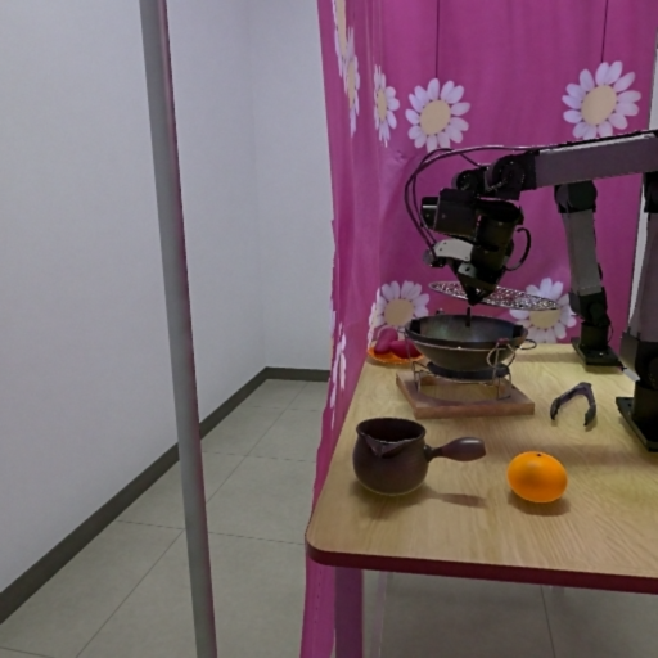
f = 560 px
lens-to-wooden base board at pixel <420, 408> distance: 102 cm
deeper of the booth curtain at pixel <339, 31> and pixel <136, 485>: pixel <136, 485>
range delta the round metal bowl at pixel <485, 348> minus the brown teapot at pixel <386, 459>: 24 cm
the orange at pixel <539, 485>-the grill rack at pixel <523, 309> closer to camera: the orange
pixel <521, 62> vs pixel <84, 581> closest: pixel <521, 62>
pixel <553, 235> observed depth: 147 cm
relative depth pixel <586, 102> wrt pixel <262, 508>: -72 cm
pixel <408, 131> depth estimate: 145 cm
